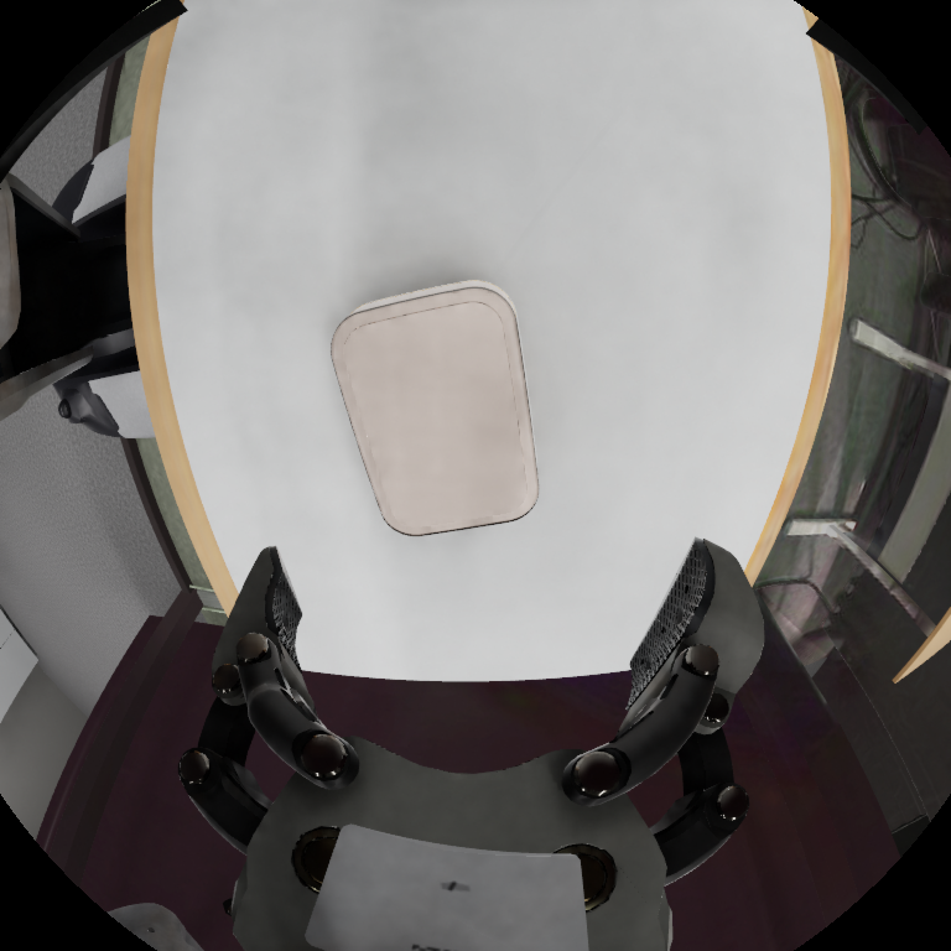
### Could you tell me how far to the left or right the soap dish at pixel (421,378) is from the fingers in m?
0.030 left

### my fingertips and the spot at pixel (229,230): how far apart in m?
0.238

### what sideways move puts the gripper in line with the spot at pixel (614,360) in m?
0.080 right

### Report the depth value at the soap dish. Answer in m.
0.178

